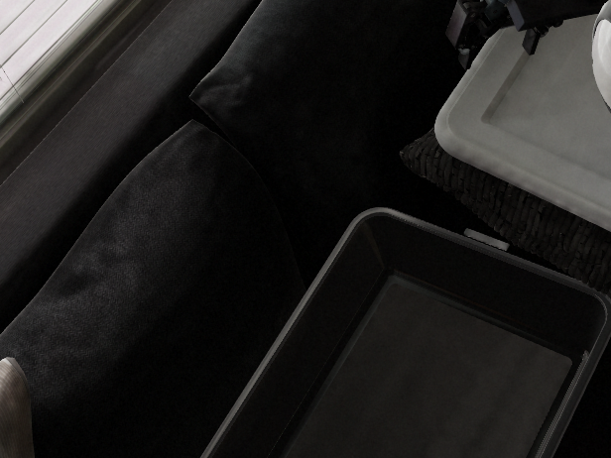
The real-world distance between the storage box located at (447, 455) and the point at (116, 279) is approximately 0.5 m.
Judging by eye, the point at (5, 286) is 1.4 m from the camera.
Seen from the camera, the storage box located at (447, 455) lies at a depth of 1.5 m.
The depth at the point at (161, 43) is 1.6 m.
Seen from the camera, the point at (408, 445) lies at a depth of 1.5 m.
The distance between the lens and the point at (116, 279) is 1.4 m.
The depth at the point at (323, 446) is 1.5 m.
Seen from the camera, the point at (151, 214) lies at a depth of 1.4 m.
